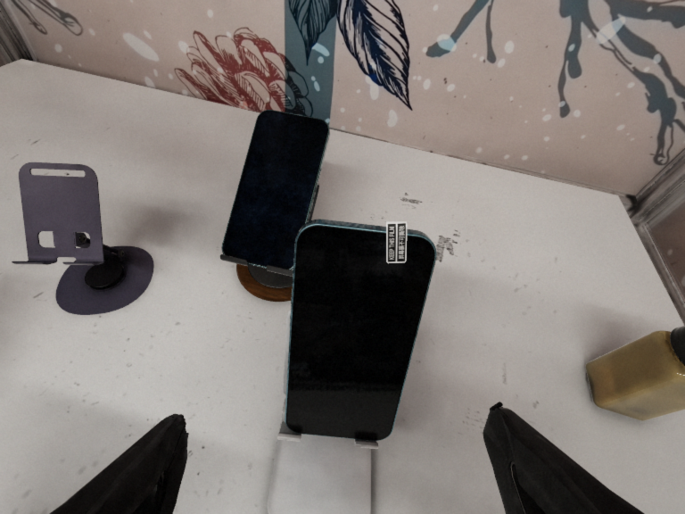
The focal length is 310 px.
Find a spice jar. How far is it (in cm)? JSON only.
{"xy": [630, 380], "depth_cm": 25.6}
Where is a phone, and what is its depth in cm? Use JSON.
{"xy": [379, 302], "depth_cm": 16.6}
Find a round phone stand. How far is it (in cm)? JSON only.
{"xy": [280, 278], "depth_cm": 32.7}
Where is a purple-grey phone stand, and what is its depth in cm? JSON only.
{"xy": [92, 271], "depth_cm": 31.0}
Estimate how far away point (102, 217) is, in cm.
36.6
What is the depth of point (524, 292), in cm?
36.2
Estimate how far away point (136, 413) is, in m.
0.245
